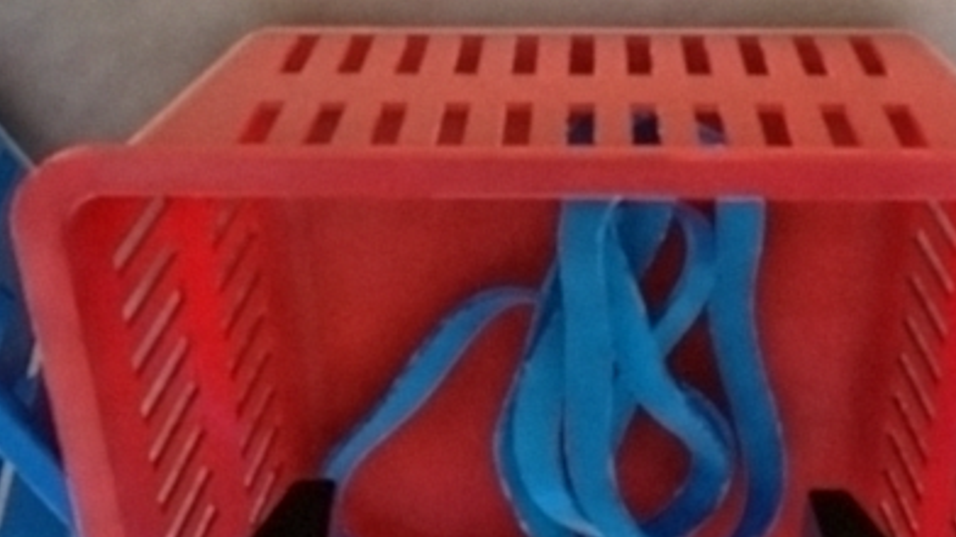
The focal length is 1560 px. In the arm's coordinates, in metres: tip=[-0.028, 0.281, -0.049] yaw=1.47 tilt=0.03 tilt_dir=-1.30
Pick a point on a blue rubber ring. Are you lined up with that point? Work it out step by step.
Blue rubber ring: pixel (581, 367)
Going straight down, the gripper lands at: (574, 243)
Offset right in the picture ≈ 0.001 m
Offset up in the picture ≈ -0.021 m
Picture right, in the arm's axes = (cos(yaw), sin(yaw)) = (cos(1.47), sin(1.47)) = (0.101, 0.995)
Picture up, in the arm's axes = (-sin(yaw), cos(yaw)) = (-0.995, 0.101)
Move = offset right × picture right + offset up × picture up = 0.001 × (0.101, 0.995) + (-0.021) × (-0.995, 0.101) = (0.021, -0.001) m
New position = tip + move = (-0.028, 0.281) + (0.021, -0.001) = (-0.007, 0.280) m
Length of the move = √(0.021² + (-0.001)²) = 0.021 m
Lined up (within 0.02 m)? 0.021 ≥ 0.02, so no
